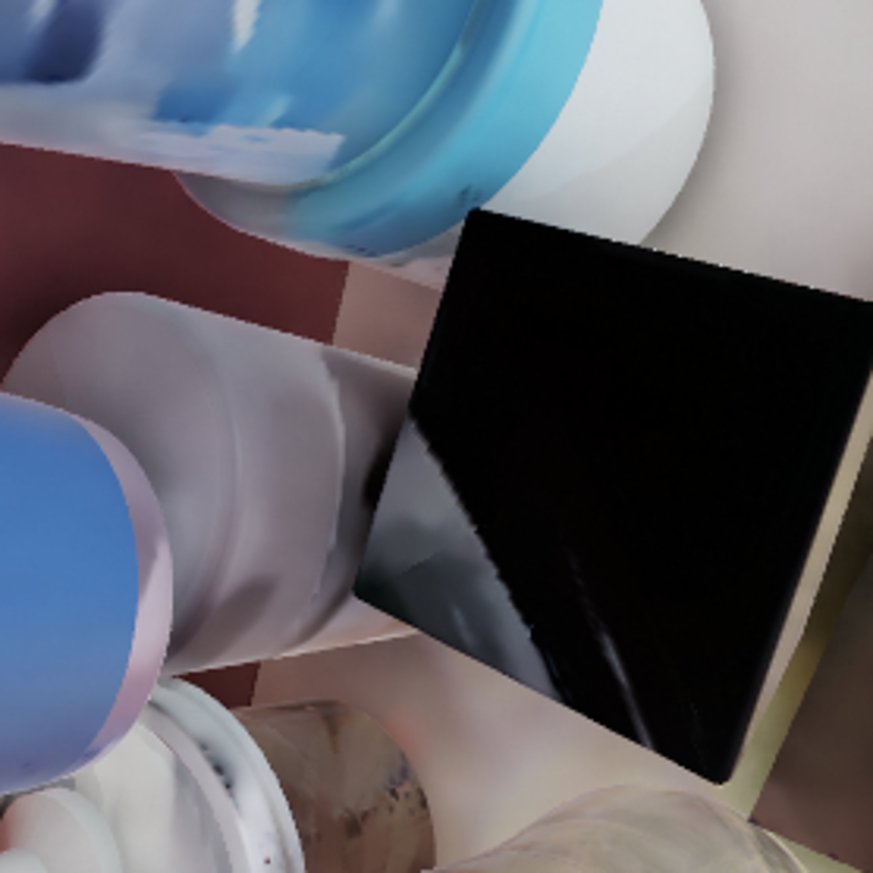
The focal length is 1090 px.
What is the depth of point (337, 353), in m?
0.213
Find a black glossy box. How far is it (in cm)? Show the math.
Location: (566, 475)
Opposite edges: (554, 699), (689, 257)
Apparent size = √((689 − 554)² + (699 − 257)²) = 462 px
Actual size ≈ 6.5 cm
Distance from the camera = focal length × actual size / apparent size = 1090 × 6.5 / 462 = 15.3 cm
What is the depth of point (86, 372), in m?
0.185
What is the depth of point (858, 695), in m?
0.186
